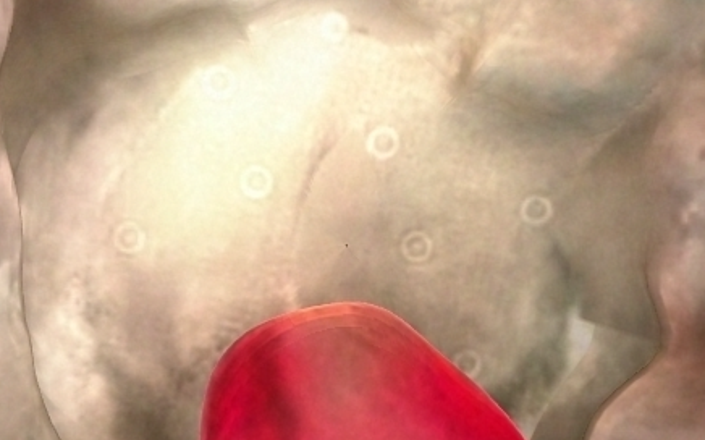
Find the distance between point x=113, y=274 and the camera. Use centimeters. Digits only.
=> 13.7
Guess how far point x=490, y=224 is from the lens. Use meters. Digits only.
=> 0.152
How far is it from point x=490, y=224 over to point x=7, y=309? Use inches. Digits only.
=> 4.8
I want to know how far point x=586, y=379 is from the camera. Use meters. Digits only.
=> 0.148
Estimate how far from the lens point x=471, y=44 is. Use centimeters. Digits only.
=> 13.1
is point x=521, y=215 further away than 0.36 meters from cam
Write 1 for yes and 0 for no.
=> 0
